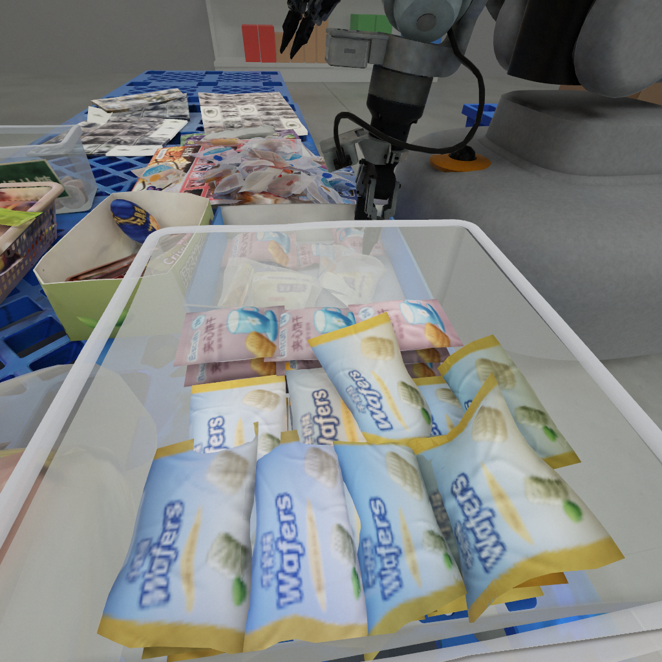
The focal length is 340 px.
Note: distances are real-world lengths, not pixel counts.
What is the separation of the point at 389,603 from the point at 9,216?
1.995 feet

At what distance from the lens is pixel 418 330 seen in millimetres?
299

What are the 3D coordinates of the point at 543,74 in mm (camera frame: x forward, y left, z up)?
(443, -278, 336)

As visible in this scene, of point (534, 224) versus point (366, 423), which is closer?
point (366, 423)

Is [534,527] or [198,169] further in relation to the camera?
[198,169]

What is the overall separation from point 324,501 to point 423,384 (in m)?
0.148

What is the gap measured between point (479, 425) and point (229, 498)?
0.529 ft

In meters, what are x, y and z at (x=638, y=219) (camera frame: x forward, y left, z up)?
(0.408, -0.371, 0.134)

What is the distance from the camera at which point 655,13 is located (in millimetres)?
348

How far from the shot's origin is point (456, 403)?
284 millimetres

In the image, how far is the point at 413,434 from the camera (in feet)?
0.829

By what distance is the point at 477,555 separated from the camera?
7.33 inches

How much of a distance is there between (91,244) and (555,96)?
738 mm

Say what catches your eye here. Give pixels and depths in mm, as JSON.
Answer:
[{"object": "snack wrapper", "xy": [271, 156], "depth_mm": 579}]

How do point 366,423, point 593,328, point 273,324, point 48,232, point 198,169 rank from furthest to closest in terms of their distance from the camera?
1. point 198,169
2. point 48,232
3. point 593,328
4. point 273,324
5. point 366,423

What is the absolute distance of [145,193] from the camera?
51.8cm

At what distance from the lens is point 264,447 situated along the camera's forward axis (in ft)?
0.793

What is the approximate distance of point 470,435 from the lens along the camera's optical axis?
0.215m
